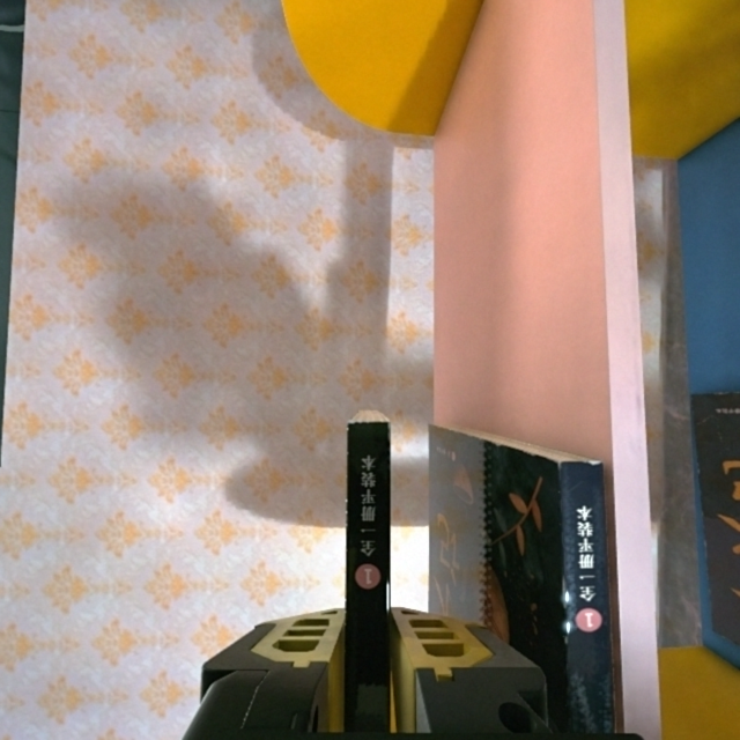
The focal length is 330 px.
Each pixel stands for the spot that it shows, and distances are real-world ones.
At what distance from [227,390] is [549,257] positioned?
16.58 inches

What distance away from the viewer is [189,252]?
1.473 ft

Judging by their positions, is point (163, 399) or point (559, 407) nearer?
point (559, 407)

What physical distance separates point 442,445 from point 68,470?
497 millimetres

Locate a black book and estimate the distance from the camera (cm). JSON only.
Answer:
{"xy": [361, 481], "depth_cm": 9.8}

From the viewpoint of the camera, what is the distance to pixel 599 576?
0.10m

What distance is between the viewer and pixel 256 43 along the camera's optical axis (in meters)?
0.46

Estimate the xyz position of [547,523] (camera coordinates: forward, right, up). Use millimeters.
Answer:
(111, 60, -52)

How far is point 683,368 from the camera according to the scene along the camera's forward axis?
1.546ft

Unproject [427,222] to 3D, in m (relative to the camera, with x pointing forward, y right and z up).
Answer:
(0.480, 0.084, 0.216)

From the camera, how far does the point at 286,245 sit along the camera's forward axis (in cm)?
46.1

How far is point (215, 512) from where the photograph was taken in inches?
17.57

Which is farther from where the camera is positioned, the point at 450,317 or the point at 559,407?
the point at 450,317

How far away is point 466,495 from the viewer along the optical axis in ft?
0.59

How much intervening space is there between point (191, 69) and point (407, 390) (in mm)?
537

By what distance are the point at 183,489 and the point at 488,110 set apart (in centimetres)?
51.7

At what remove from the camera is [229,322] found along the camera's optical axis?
1.485 ft

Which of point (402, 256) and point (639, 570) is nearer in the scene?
point (639, 570)
